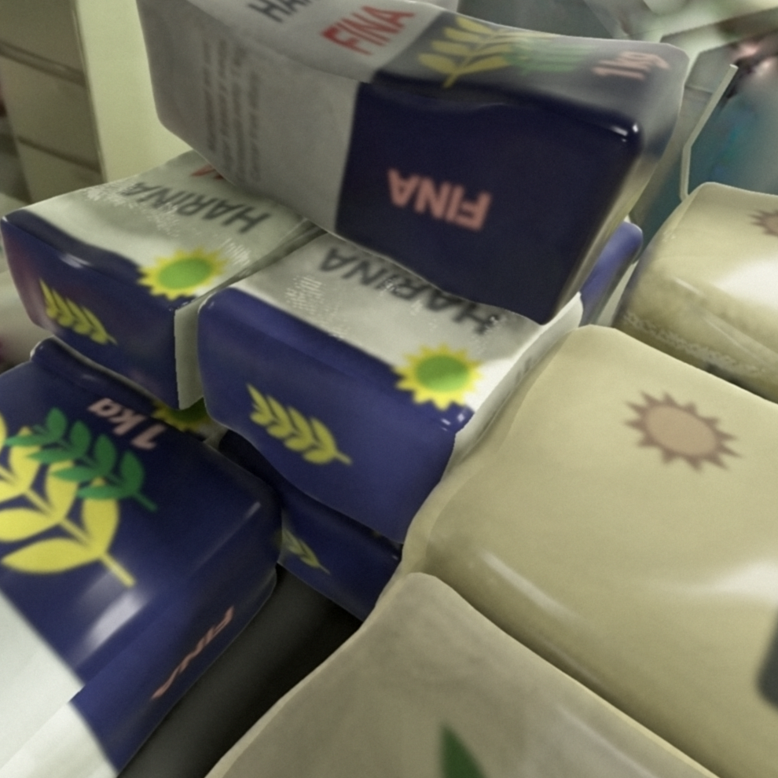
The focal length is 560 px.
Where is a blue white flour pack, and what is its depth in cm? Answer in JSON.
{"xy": [387, 172], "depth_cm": 17.0}
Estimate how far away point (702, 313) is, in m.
0.19
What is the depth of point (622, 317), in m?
0.21
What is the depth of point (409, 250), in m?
0.18
